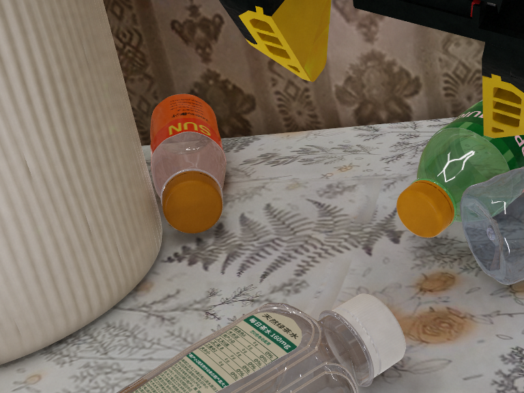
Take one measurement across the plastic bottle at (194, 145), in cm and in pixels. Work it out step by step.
Real span ≈ 5.2 cm
Edges: (150, 152), (221, 142)
Span in pixels = √((221 − 150)² + (152 − 142)²) = 72 px
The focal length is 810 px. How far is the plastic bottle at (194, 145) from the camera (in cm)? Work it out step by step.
Depth = focal length × real span ÷ span in pixels = 810 × 5.2 ÷ 72 = 58.5 cm
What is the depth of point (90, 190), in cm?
46.6
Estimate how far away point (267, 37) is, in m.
0.365
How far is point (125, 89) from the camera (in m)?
0.516
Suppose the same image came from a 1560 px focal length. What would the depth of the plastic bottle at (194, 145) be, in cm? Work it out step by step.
Depth = focal length × real span ÷ span in pixels = 1560 × 5.2 ÷ 72 = 112.7 cm
